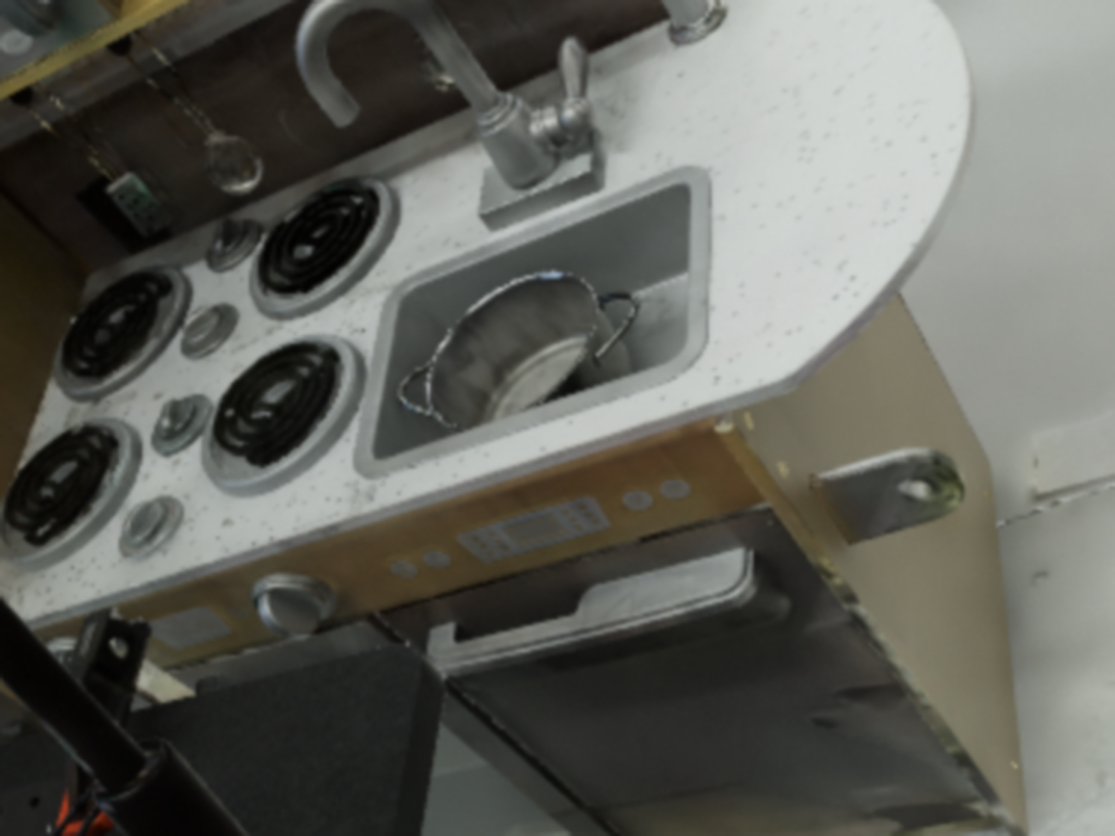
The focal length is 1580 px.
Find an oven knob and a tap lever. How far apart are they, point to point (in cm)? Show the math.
Oven knob: at (286, 612), depth ≈ 104.8 cm
Tap lever: at (579, 108), depth ≈ 103.0 cm
Gap in the image plane ≈ 38.2 cm
Depth gap = 104.8 − 103.0 = 1.8 cm
Distance = √(gap in the image plane² + depth gap²) = √(38.2² + 1.8²) = 38.2 cm
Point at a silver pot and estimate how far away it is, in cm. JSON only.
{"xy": [538, 360], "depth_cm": 109.2}
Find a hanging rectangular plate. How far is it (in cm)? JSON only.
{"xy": [131, 182], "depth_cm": 121.2}
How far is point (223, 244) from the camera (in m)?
1.244
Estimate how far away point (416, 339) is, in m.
1.100
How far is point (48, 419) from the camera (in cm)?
126.1
